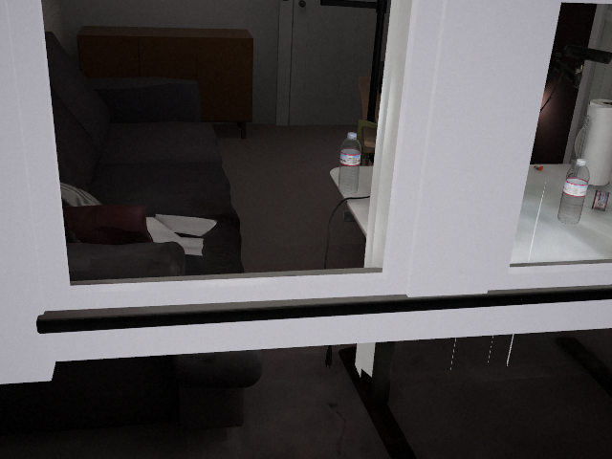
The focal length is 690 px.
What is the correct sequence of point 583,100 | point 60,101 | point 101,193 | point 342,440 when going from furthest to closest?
point 583,100 → point 60,101 → point 101,193 → point 342,440

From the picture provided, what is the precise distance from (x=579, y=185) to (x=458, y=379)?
918 mm

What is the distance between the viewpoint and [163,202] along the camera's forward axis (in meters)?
2.92

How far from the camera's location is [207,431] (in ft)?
7.43

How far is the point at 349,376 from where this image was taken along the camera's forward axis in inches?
101.03

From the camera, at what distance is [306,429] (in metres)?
2.30

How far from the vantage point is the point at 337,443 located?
7.364 feet

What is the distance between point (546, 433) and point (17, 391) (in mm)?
1700

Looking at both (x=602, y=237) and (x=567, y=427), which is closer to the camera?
(x=602, y=237)

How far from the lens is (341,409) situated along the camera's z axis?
2.40m

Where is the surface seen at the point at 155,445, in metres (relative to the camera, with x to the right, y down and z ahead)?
(-0.477, 0.683, 2.196)

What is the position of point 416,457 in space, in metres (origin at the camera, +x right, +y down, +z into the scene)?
(0.346, 0.714, 2.172)

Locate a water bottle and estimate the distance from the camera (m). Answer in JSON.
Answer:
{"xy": [569, 203], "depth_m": 2.057}

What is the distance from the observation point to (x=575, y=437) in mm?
2326

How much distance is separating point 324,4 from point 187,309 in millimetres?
1684

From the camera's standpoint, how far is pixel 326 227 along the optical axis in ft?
12.50

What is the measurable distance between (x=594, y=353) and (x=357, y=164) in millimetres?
1372

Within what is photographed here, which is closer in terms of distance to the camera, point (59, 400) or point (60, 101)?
point (59, 400)
